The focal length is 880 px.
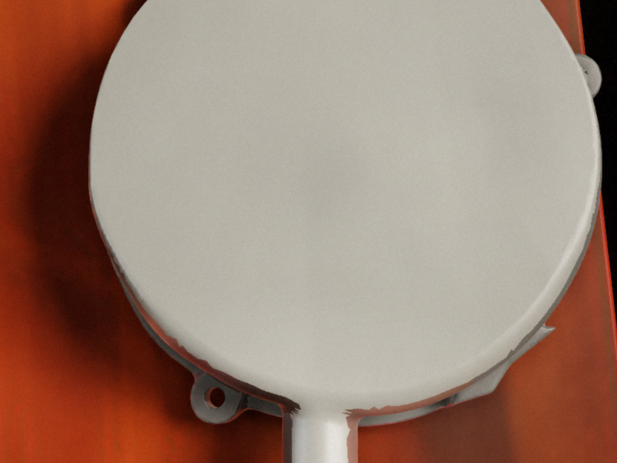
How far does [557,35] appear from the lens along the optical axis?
0.663ft

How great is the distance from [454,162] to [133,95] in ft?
0.244

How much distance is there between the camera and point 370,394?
7.58 inches

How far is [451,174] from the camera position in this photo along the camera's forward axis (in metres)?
0.198

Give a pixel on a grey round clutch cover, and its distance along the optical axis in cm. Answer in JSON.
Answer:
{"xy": [351, 133], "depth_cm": 19.9}

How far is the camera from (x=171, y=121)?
0.200 m

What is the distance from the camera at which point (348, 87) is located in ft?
0.658

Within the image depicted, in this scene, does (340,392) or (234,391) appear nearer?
(340,392)

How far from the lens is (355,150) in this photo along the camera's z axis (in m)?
0.199

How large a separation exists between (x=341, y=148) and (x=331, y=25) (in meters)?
0.029

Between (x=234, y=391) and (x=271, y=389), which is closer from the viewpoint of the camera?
(x=271, y=389)

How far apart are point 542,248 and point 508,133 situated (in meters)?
0.027

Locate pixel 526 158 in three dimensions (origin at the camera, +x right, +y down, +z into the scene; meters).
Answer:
(0.049, -0.016, 0.198)

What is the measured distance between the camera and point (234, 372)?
19.3 cm

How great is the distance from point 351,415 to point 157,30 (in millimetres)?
98

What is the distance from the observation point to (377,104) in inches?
7.88

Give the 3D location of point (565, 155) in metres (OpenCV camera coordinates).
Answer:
(0.058, -0.017, 0.198)
